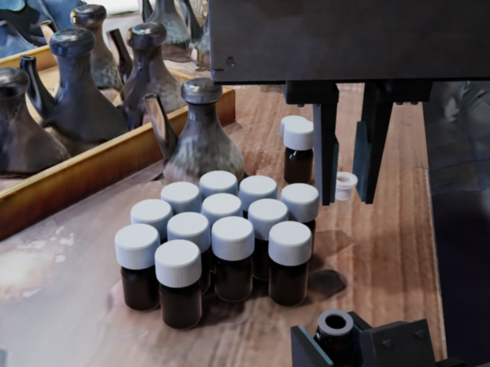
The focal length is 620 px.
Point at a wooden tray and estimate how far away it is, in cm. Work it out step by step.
Location: (64, 182)
Edge pixels: (65, 160), (83, 196)
Apparent span = √((83 − 65)² + (196 − 160)²) = 40 px
True span ≈ 3.4 cm
Distance = focal length × true span / apparent span = 620 × 3.4 / 40 = 52.7 cm
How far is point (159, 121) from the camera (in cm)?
49.9
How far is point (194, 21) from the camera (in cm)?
75.4
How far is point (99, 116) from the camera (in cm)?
54.2
